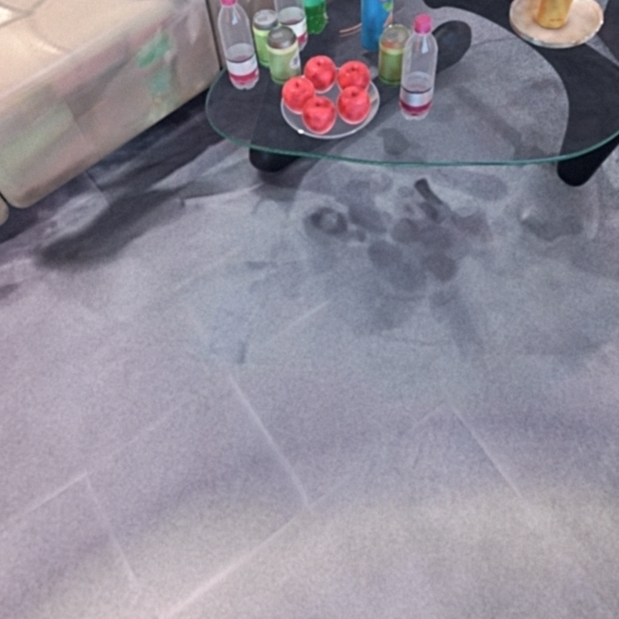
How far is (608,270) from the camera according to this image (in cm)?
150.1

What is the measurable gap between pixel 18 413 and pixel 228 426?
0.508 m

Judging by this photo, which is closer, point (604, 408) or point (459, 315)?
point (604, 408)

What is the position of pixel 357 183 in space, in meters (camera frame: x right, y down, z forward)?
(0.133, -0.349, 1.682)

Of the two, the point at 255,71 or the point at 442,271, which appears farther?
the point at 442,271

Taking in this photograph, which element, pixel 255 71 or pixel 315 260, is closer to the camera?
pixel 255 71

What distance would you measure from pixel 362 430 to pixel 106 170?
1.069 meters

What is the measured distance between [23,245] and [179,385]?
0.644m

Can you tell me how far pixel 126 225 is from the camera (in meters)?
1.670

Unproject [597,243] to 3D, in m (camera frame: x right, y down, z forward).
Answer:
(0.721, -0.165, 1.538)

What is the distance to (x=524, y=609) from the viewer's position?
1.174 m

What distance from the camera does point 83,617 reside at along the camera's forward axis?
1.216m

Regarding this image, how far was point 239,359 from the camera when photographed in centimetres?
145.6

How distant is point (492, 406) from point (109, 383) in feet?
2.915

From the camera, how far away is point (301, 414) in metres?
1.382

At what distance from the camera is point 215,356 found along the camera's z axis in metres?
1.465

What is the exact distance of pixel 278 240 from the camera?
1612mm
